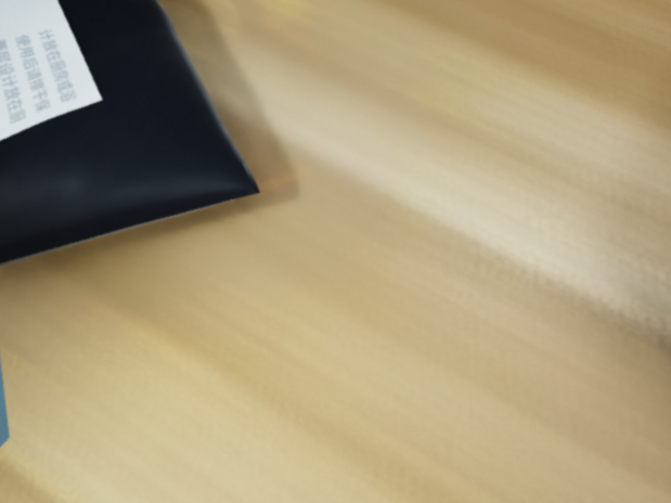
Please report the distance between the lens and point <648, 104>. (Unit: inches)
about 12.6 inches
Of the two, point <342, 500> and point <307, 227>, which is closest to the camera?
point <342, 500>
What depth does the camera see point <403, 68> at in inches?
about 13.1 inches
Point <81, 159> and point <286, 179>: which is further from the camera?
point <286, 179>
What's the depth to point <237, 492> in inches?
about 9.9 inches
